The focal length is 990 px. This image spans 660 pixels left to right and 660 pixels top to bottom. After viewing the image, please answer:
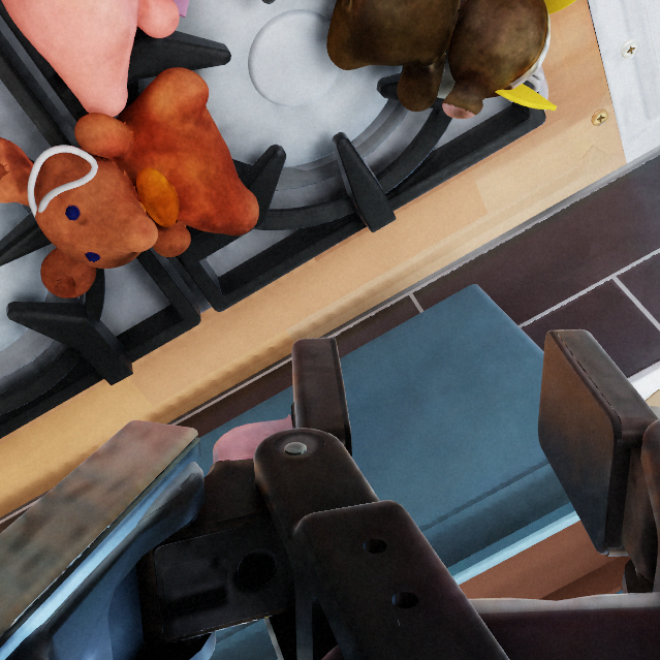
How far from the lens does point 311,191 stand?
359 mm

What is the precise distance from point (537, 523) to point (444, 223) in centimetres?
17.0

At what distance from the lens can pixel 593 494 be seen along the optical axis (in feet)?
0.478

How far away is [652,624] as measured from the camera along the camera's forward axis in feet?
0.313

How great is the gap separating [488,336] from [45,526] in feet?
0.828

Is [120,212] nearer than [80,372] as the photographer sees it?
Yes

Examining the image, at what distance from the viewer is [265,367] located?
1.383 ft

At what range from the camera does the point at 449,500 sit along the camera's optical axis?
0.292 m

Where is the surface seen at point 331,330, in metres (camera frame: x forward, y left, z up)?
(0.420, 0.000, 0.000)

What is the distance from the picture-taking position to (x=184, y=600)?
0.119 meters

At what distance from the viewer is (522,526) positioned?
0.272 meters

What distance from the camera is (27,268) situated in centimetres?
33.6

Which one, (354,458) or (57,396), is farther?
(57,396)

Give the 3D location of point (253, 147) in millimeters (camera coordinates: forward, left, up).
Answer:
(335, 26, 61)

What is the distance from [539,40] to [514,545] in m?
0.142

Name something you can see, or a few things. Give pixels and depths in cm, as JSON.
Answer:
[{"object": "brown plush toy", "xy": [507, 29], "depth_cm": 28.2}, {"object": "dark orange plush toy", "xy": [185, 176], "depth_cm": 28.8}]

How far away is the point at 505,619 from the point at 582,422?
59 millimetres

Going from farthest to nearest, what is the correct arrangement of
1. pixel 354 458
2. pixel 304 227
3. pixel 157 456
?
1. pixel 304 227
2. pixel 354 458
3. pixel 157 456
